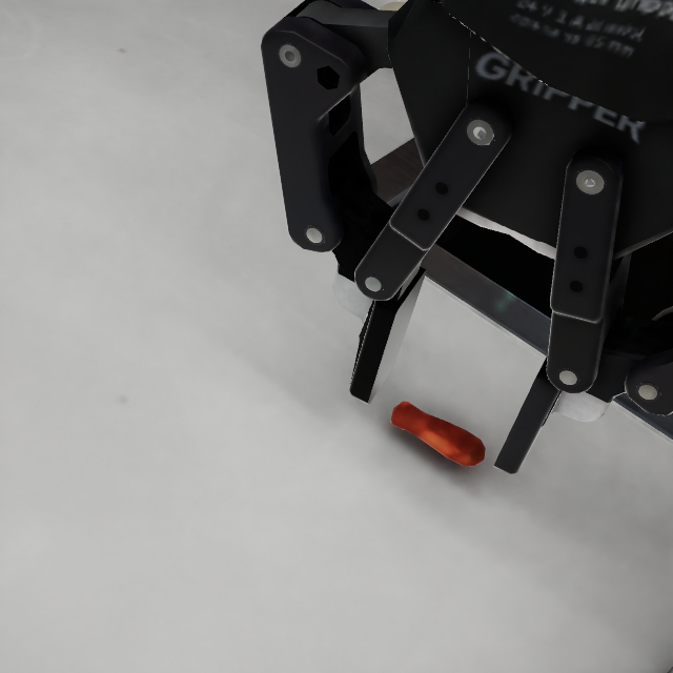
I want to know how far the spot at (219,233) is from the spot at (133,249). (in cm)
roughly 3.0 centimeters

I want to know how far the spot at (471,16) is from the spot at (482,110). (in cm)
roughly 3.0 centimeters

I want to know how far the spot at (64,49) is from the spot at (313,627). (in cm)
roughly 25.5 centimeters

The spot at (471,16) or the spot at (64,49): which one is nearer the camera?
the spot at (471,16)

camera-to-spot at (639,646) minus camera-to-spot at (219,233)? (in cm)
roughly -8.1 centimeters

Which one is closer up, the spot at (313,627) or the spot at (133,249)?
the spot at (313,627)

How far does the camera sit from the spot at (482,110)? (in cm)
roughly 25.3 centimeters

